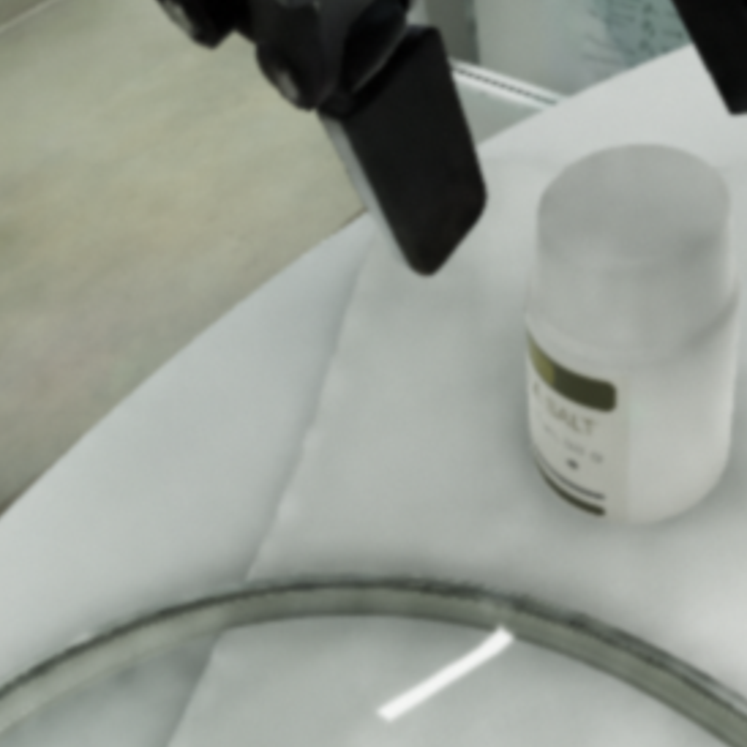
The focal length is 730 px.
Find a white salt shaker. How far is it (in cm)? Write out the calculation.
Location: (603, 404)
Edge pixels: (529, 396), (732, 388)
Apparent size = √((732 − 529)² + (396 − 388)²) = 203 px
True size ≈ 3.7 cm
Depth = focal length × true size / apparent size = 730 × 3.7 / 203 = 13.3 cm
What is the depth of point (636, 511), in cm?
14.9
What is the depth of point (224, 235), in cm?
143.3
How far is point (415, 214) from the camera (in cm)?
12.4
